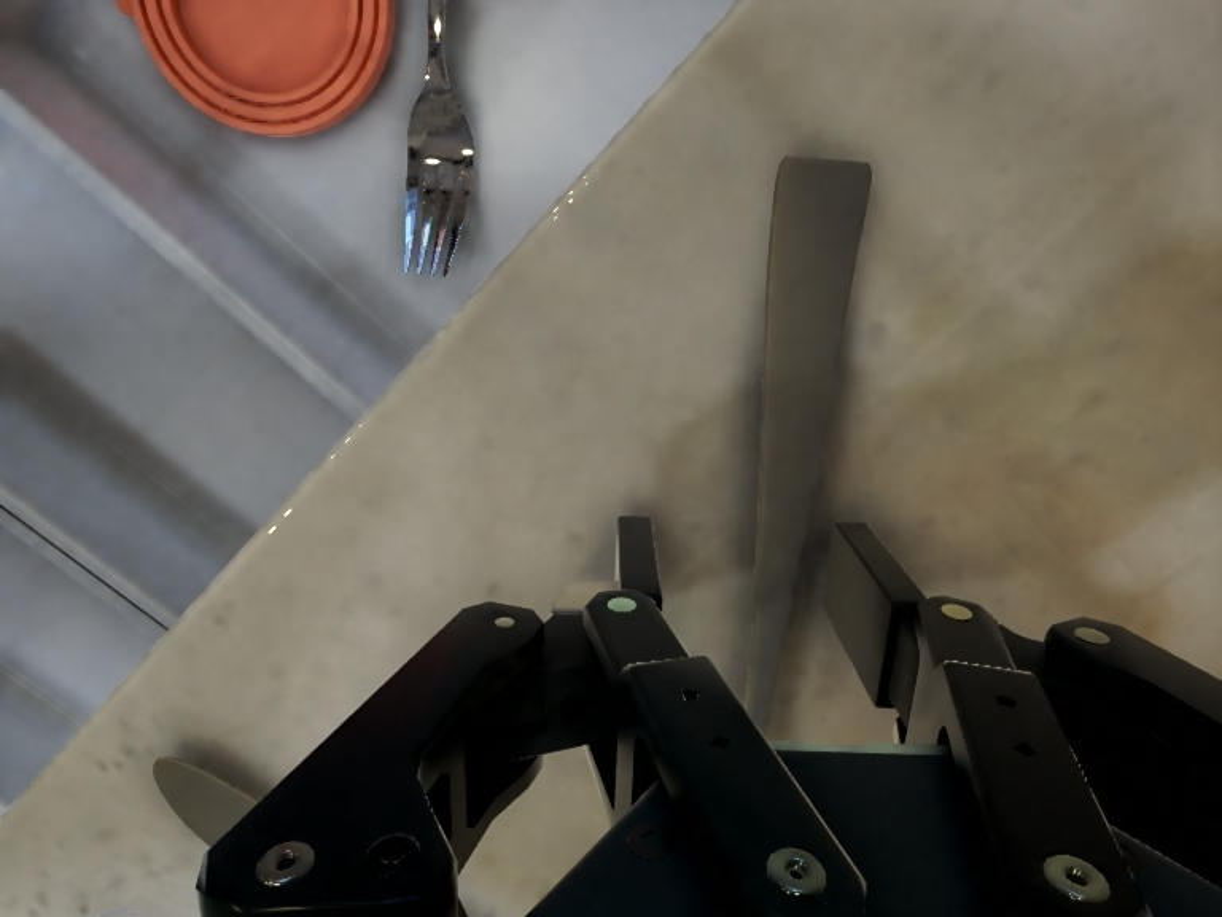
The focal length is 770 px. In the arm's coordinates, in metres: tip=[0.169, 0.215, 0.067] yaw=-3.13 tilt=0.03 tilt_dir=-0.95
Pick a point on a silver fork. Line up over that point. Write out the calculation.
Silver fork: pixel (441, 110)
Where the gripper would land: (715, 499)
Offset right in the image ~ -0.096 m
Offset up in the image ~ 0.107 m
Image right, in the arm's axes = (cos(yaw), sin(yaw)) = (cos(-3.13), sin(-3.13)) = (-1.000, -0.012)
Image up, in the arm's axes = (-sin(yaw), cos(yaw)) = (0.012, -1.000)
Move = offset right * image right + offset up * image up = -0.096 * (-1.000, -0.012) + 0.107 * (0.012, -1.000) = (0.097, -0.106) m
New position = tip + move = (0.169, 0.215) + (0.097, -0.106) = (0.266, 0.109) m
Distance to move = sqrt(0.097**2 + (-0.106)**2) = 0.144 m
Lined up before the move (within 0.02 m)? 0.144 >= 0.02, so no
